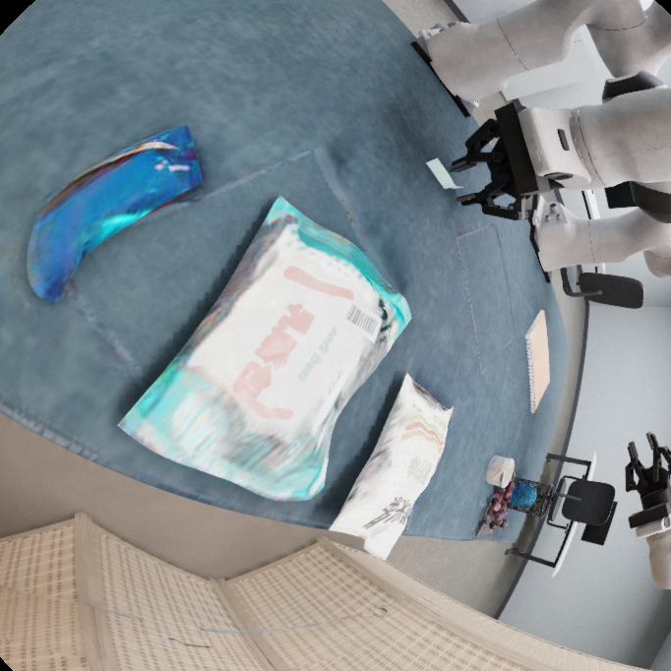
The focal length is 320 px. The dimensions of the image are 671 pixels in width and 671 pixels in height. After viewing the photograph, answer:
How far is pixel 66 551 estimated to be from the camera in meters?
0.477

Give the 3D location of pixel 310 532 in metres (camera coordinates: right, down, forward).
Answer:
(-0.111, 0.827, 1.168)

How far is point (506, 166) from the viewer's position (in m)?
0.309

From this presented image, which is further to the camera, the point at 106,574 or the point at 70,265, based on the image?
the point at 106,574

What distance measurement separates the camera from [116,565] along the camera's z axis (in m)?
0.558

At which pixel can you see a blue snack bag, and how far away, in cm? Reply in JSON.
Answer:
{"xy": [145, 176], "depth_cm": 16.8}

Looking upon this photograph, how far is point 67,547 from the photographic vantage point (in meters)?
0.492

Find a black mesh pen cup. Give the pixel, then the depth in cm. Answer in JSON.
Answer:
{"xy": [517, 480], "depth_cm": 62.3}

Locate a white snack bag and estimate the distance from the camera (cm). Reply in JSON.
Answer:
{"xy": [412, 468], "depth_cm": 29.4}

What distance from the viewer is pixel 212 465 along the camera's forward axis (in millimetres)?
195

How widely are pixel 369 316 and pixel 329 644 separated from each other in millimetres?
998

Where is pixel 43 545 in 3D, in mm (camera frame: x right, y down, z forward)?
(-803, 556, 471)

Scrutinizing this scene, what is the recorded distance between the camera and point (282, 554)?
1083 mm

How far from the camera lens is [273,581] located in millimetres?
919

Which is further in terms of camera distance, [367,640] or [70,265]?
[367,640]

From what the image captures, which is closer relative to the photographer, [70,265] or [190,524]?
[70,265]

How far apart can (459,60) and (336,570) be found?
4.894 feet

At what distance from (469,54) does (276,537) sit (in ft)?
4.958

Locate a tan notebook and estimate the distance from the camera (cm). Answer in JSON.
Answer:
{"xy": [537, 356], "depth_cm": 64.9}

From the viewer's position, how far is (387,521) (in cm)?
28.3

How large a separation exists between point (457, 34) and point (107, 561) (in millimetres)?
1367
